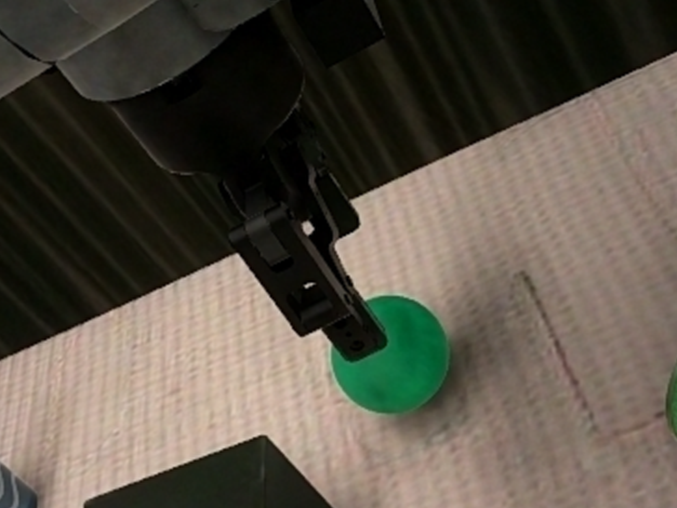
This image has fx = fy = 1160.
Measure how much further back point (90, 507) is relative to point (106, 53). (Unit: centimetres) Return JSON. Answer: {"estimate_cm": 13.0}
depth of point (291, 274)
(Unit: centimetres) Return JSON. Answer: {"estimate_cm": 46.0}
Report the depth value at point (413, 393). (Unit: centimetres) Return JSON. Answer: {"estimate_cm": 58.0}
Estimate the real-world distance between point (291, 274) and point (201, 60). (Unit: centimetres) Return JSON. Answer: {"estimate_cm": 9.0}
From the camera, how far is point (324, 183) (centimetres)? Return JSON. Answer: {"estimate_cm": 57.2}
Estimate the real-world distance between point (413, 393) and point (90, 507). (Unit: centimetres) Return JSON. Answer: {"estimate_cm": 16.6}
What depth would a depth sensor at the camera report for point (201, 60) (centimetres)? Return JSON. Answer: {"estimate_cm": 43.6}
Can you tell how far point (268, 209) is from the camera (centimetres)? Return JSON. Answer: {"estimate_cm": 45.1}
